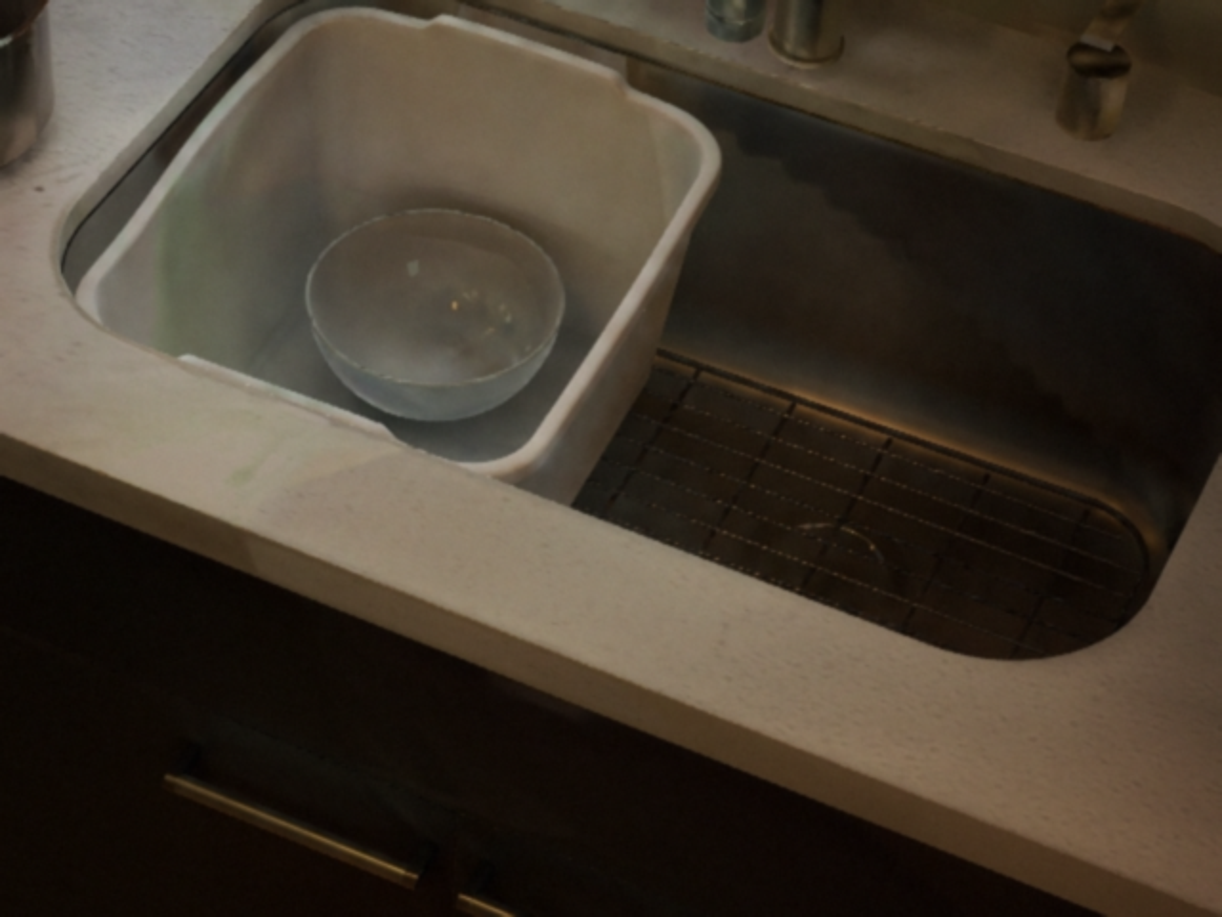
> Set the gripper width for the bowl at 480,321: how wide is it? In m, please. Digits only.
0.17
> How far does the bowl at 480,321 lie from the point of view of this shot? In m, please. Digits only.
2.25
